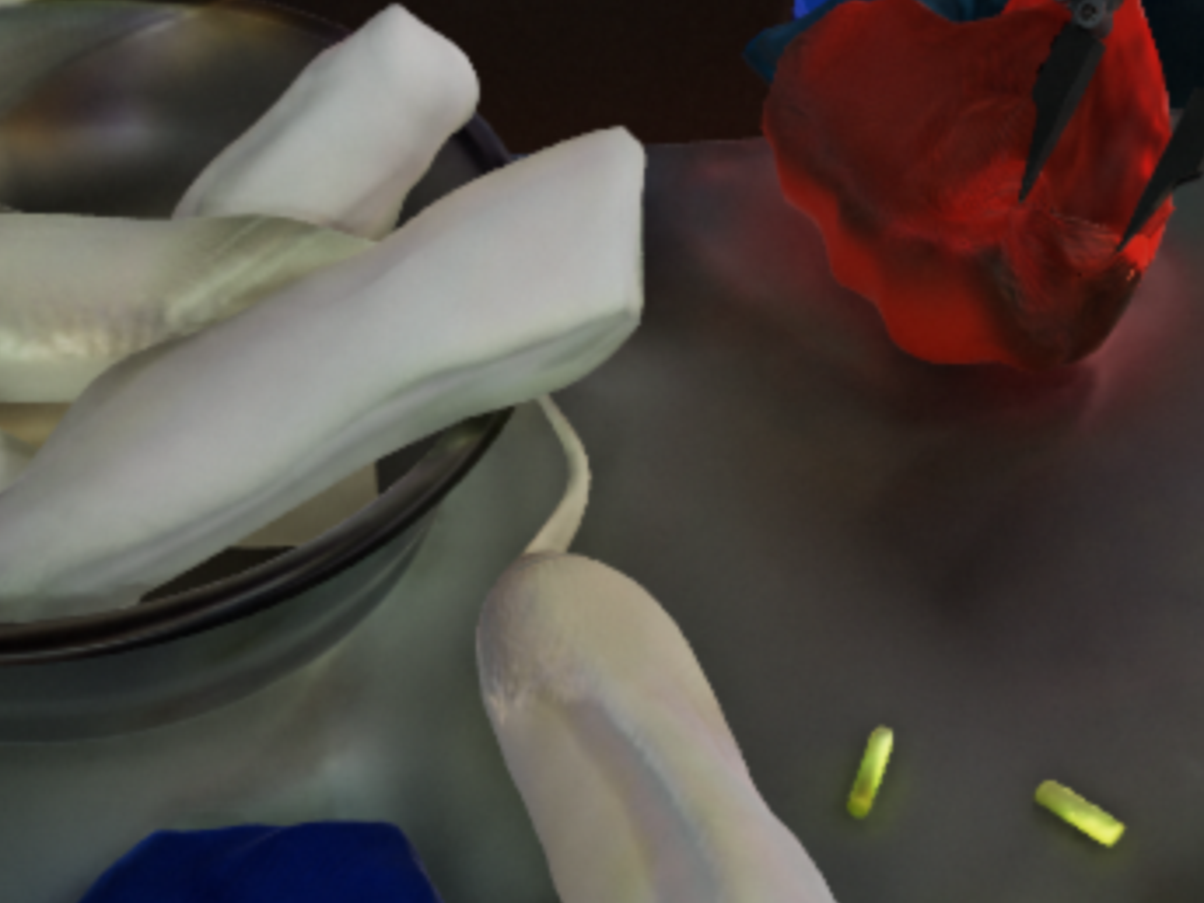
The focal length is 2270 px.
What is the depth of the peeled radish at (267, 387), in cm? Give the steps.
Actual size ≈ 6.1 cm
Edge pixels: (231, 315), (319, 493)
Apparent size = √((319 - 231)² + (493 - 315)²) = 199 px
Depth = focal length · actual size / apparent size = 2270 · 6.1 / 199 = 69.6 cm
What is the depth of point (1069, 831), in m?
0.74
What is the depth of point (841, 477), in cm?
84.1
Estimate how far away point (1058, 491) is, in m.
0.84
